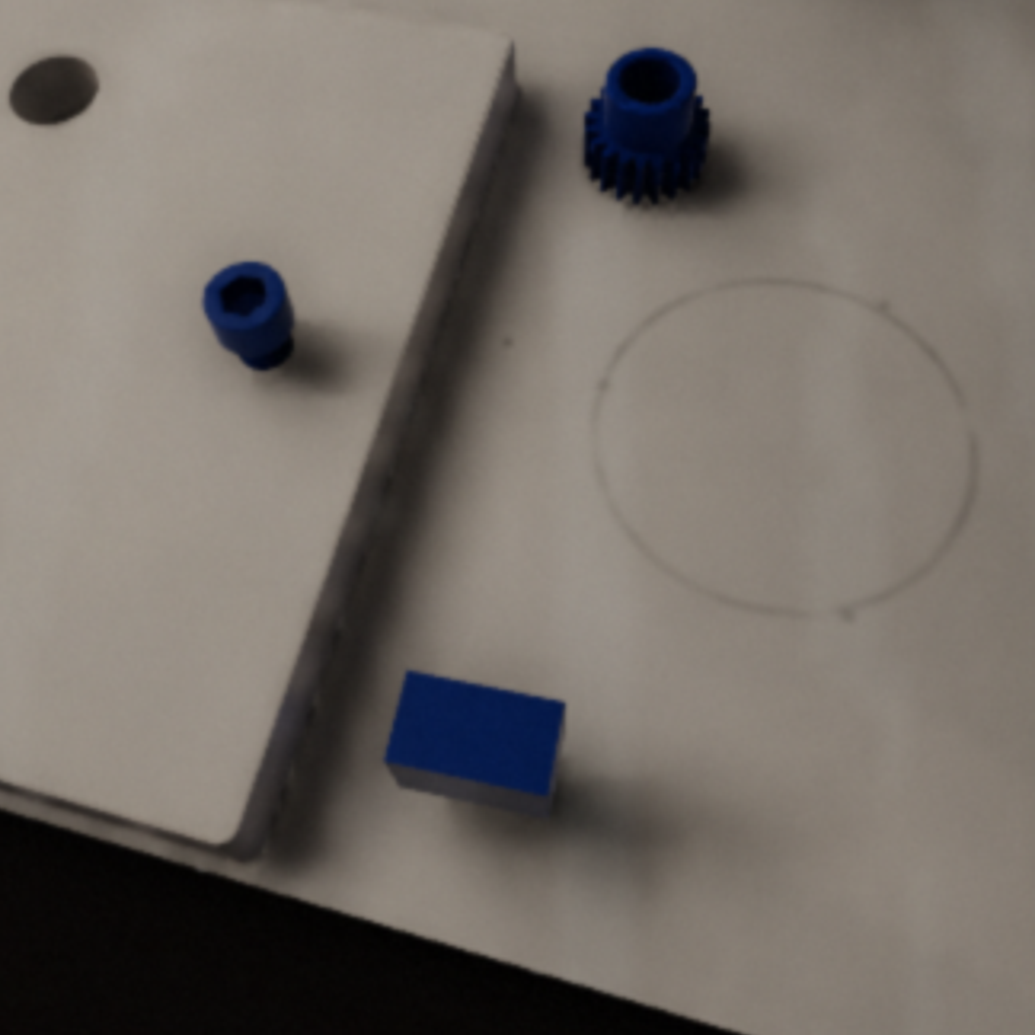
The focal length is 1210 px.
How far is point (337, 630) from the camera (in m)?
0.188
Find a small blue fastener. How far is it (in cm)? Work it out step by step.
Location: (241, 327)
Opposite edges: (232, 265), (271, 369)
Apparent span = √((271 − 232)² + (369 − 265)²) = 111 px
Physical span ≈ 1.8 cm
Distance from the camera = focal length × physical span / apparent span = 1210 × 1.8 / 111 = 19.6 cm
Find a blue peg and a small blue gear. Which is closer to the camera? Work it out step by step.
Blue peg: at (519, 758), depth ≈ 15.1 cm
Small blue gear: at (624, 142), depth ≈ 21.3 cm
Compare the depths: 15.1 < 21.3
Answer: blue peg
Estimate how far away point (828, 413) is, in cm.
19.9
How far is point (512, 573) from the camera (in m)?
0.191
